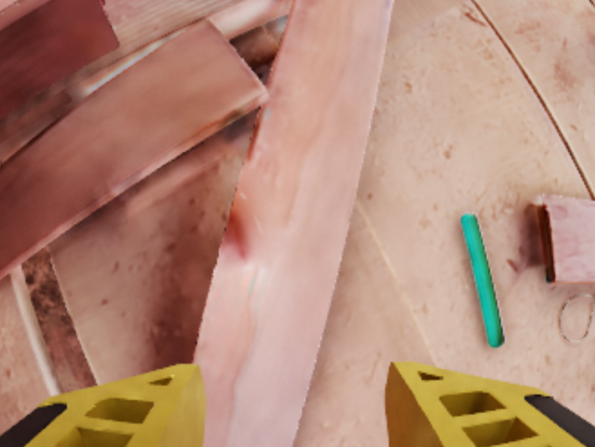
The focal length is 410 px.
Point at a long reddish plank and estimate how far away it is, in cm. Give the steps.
Pixel: (250, 355)
Opposite edges: (226, 224), (341, 253)
Size in the image = sqrt((341 - 226)**2 + (253 - 224)**2) = 119 px
Physical size ~ 6.3 cm
Depth = focal length * physical size / size in the image = 410 * 6.3 / 119 = 21.7 cm
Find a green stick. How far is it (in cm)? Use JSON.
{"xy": [489, 319], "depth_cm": 23.7}
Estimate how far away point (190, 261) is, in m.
0.23
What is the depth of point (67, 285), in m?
0.22
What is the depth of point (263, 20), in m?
0.28
